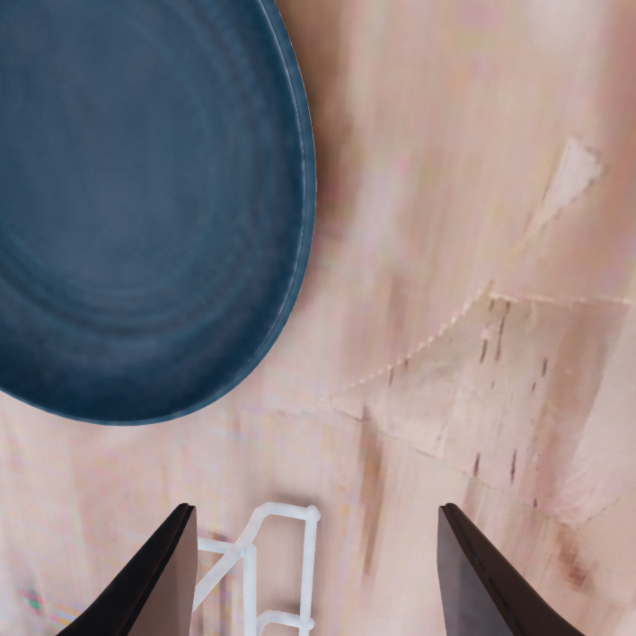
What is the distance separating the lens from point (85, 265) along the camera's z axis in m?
0.214

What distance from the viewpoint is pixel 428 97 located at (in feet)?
0.522

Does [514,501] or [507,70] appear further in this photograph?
[514,501]

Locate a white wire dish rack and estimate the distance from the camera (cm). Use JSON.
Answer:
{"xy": [242, 549], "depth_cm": 21.1}

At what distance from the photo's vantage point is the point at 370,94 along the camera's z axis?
0.536 feet

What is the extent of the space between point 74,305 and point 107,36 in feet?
0.348

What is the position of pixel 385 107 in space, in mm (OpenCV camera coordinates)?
(21, -64, 163)

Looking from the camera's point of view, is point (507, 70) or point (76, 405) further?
point (76, 405)

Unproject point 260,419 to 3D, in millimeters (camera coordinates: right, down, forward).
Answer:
(-24, 43, 226)

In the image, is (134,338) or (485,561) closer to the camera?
(485,561)

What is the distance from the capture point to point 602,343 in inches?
6.81

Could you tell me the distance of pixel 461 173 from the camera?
0.165 metres

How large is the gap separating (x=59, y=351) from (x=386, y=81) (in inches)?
6.69

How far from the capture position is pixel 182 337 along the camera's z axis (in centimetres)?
21.1

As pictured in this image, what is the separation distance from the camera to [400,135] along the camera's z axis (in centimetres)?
16.5

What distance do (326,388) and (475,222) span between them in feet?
0.279

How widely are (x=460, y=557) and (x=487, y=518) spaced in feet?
0.491

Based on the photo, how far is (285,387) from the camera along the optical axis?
21.6 cm
